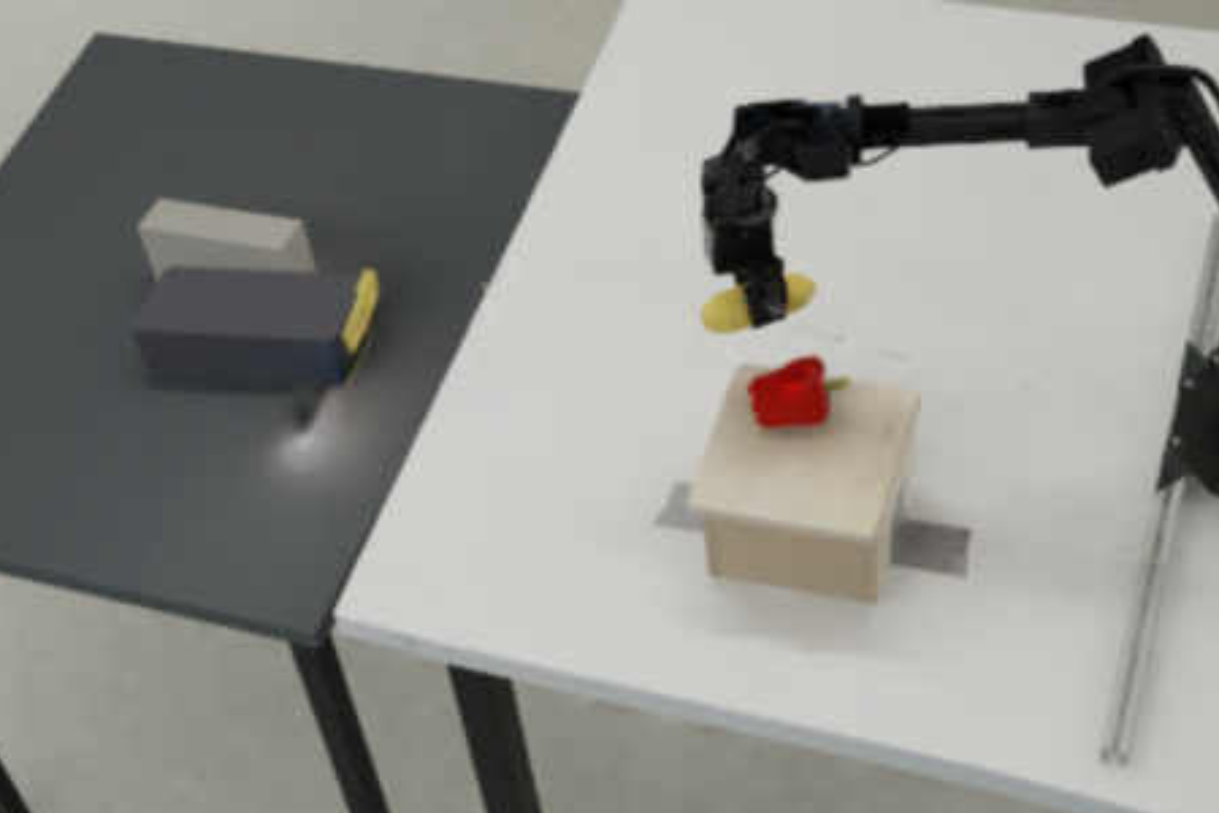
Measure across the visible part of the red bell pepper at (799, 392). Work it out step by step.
Actual size ≈ 5.2 cm
Edges: (786, 363), (813, 424)
Size in the image = √((813 − 786)² + (424 − 363)²) = 67 px
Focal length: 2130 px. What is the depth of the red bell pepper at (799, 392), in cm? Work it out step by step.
Distance from the camera = focal length × actual size ÷ size in the image = 2130 × 5.2 ÷ 67 = 165.3 cm
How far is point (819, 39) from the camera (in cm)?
213.0
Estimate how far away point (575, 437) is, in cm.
186.5
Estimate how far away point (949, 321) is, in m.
1.871
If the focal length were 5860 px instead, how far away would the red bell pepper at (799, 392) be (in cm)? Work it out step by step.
Distance from the camera = focal length × actual size ÷ size in the image = 5860 × 5.2 ÷ 67 = 454.8 cm
